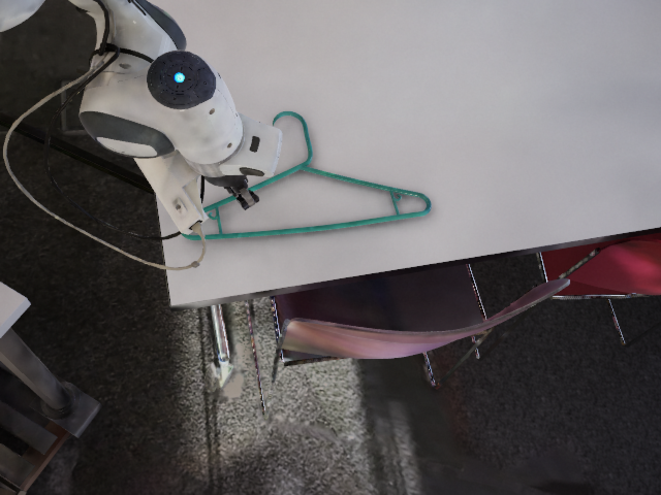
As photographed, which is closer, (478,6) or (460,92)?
(460,92)

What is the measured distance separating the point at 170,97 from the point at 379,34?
0.690 m

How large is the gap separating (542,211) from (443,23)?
46.1cm

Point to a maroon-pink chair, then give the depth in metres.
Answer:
(305,324), 0.952 metres

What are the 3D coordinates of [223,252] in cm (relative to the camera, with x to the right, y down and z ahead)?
(-16.6, 0.7, 94.9)

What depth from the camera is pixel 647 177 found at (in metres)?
1.164

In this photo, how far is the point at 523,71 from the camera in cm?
123.8

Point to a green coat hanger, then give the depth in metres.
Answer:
[306, 162], 1.034 metres

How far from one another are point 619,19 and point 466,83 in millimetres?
453

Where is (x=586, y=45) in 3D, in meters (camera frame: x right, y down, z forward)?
(0.546, -0.431, 1.304)

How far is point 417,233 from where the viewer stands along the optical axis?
1.023 m

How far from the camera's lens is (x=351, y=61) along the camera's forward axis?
1173 millimetres

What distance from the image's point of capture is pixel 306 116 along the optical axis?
3.594ft

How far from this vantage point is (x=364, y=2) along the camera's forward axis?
1.251 meters

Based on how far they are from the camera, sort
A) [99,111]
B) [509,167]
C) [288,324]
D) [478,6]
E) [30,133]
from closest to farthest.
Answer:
[99,111] → [288,324] → [509,167] → [478,6] → [30,133]

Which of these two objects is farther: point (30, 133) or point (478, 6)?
point (30, 133)

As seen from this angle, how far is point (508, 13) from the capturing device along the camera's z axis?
1.309 m

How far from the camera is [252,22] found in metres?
1.176

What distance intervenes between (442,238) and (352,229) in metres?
0.154
